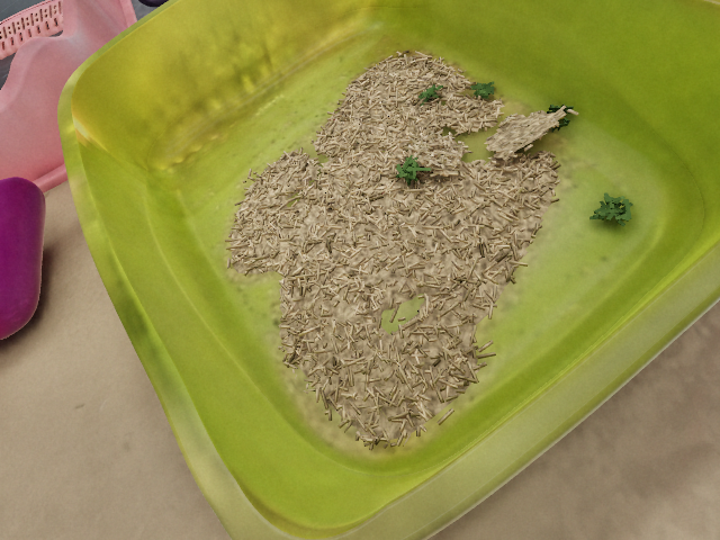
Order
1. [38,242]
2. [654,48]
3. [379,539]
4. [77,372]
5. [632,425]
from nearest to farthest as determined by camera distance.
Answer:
[379,539] → [632,425] → [654,48] → [77,372] → [38,242]

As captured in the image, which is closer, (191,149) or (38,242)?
(38,242)

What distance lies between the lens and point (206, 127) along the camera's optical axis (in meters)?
0.34

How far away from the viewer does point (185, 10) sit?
302 millimetres

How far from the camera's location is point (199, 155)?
32.8 cm

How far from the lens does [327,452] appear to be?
0.18m

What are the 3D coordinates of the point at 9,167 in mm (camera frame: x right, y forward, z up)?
(-298, 347, 88)

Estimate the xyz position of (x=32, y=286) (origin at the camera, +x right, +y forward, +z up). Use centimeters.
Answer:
(-22.1, 27.5, -1.1)

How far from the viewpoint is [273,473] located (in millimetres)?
138

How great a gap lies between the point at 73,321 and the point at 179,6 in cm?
23.8

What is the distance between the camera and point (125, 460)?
21.8 cm

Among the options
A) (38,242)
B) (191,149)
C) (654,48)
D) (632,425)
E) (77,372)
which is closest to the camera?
(632,425)

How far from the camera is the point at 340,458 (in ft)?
0.60

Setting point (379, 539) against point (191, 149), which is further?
point (191, 149)

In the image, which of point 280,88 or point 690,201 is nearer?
point 690,201

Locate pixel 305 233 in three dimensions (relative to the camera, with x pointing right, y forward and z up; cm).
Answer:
(-3.4, 25.8, 2.3)

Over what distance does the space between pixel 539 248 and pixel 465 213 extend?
0.04 m

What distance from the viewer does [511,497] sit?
0.17 meters

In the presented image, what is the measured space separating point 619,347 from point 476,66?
0.25 metres

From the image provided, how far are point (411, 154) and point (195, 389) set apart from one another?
0.600 ft

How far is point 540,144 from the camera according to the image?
9.93 inches

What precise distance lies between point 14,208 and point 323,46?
268 millimetres
